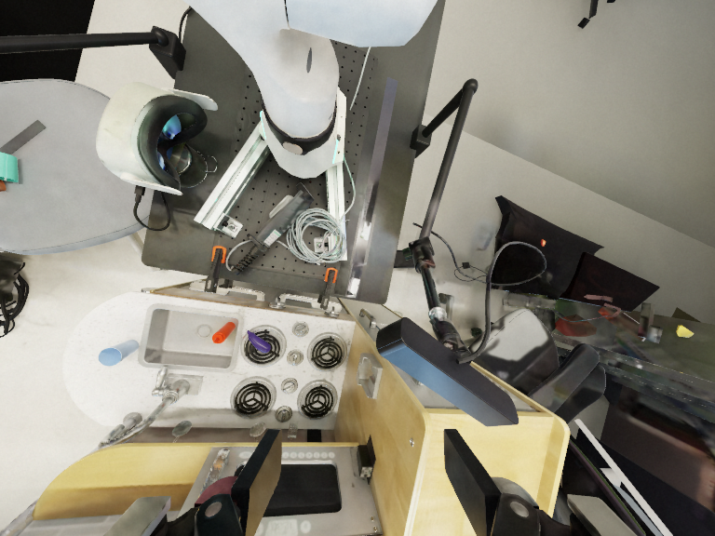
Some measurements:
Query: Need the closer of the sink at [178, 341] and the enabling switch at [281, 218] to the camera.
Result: the enabling switch
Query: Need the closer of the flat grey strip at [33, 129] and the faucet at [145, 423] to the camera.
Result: the faucet
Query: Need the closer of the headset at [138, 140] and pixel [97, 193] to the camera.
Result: the headset at [138, 140]
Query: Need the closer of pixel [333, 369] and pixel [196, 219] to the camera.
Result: pixel [196, 219]
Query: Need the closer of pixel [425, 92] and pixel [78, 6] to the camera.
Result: pixel [425, 92]
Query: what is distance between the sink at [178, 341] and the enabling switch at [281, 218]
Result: 567 millimeters
